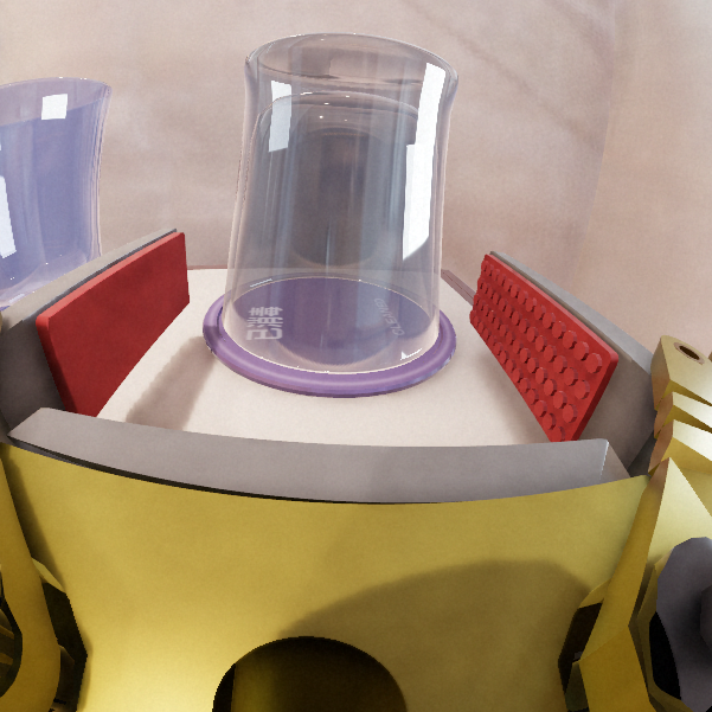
**Depth of the clear glass at (340, 198) from the viewer?
A) 7.3 cm
B) 12.3 cm**
A

**Determine the distance from the clear glass at (340, 198) to the spot at pixel (238, 664).
A) 17.1 cm
B) 7.9 cm**
B

**Estimate depth: the coaster at (401, 374).
A) 5.5 cm
B) 9.4 cm**
B

**Say the depth of the spot at pixel (203, 273).
A) 68.9 cm
B) 32.8 cm
C) 7.4 cm
D) 15.6 cm**
D

**the camera and the spot at pixel (435, 659) more than 2.8 cm apart?
A) Yes
B) No**
B

**distance the coaster at (401, 374) and the spot at pixel (435, 659)
A) 8.3 cm
B) 17.7 cm**
A

